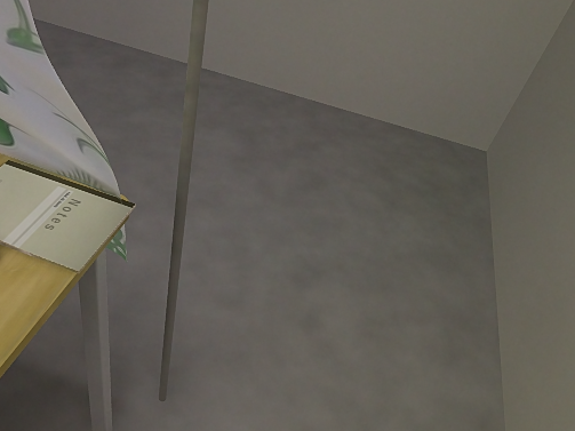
**Could you check if the pale grey-green notebook at (33, 225) is closer to the camera than 100 cm?**
yes

**Estimate the camera's range to pixel (280, 177).**
219 cm

**Depth estimate for pixel (381, 230), please.**
208 cm

**Can you tell me which is farther away, pixel (289, 232) or pixel (71, 326)?**
pixel (289, 232)

**Compute the depth of pixel (276, 148) in camera coordinates.**
233 cm

**What's nearer the camera in this picture, pixel (242, 121) or pixel (384, 244)?**
pixel (384, 244)

**what is distance between pixel (289, 232) and the pale grey-green notebook at (33, 225)**
125 cm

